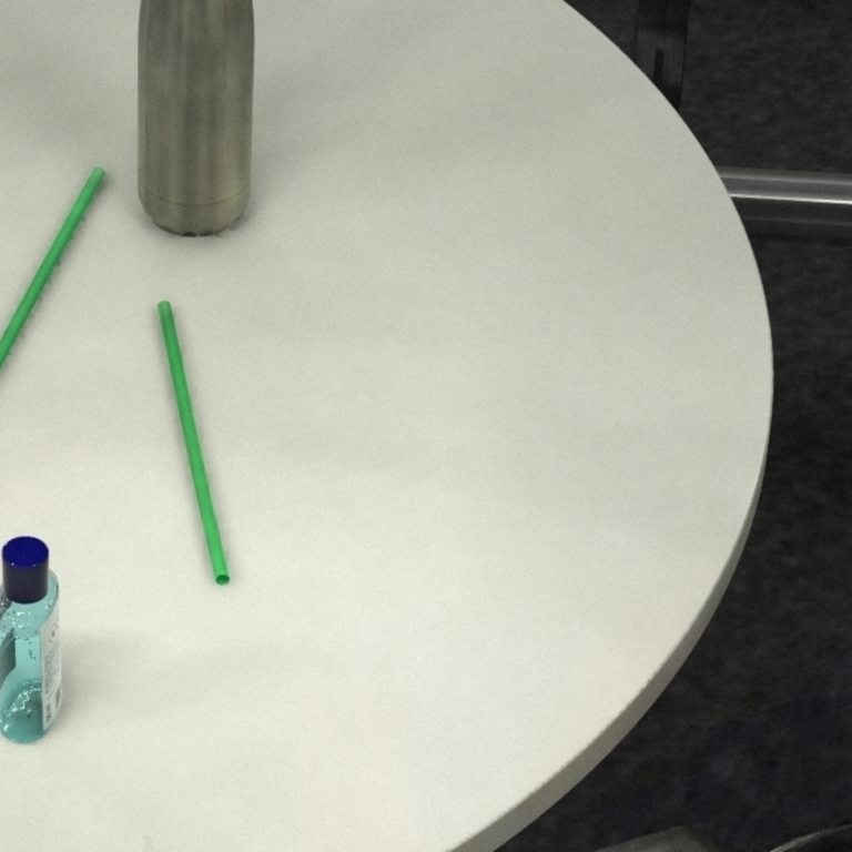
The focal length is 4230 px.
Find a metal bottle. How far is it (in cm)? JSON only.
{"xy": [189, 100], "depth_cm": 249.7}
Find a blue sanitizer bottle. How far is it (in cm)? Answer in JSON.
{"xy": [18, 711], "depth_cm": 220.5}
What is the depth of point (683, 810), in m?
3.242
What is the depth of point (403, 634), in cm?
229.4
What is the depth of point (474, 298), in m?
2.527
